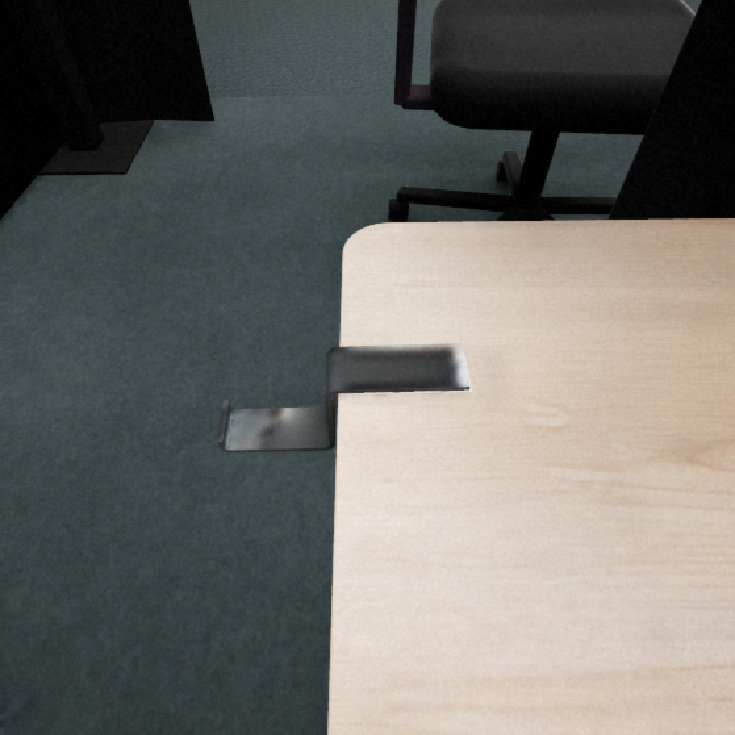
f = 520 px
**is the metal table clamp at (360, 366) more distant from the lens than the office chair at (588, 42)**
No

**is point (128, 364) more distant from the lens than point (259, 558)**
Yes

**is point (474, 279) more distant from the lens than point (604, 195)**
No

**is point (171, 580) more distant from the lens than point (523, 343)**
Yes

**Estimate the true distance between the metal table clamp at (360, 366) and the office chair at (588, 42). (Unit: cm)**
The segment joining the metal table clamp at (360, 366) and the office chair at (588, 42) has a length of 91.2 cm.

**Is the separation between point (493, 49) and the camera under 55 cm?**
No

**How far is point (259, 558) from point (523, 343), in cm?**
Point (523, 343) lies at a distance from point (259, 558) of about 67.4 cm.

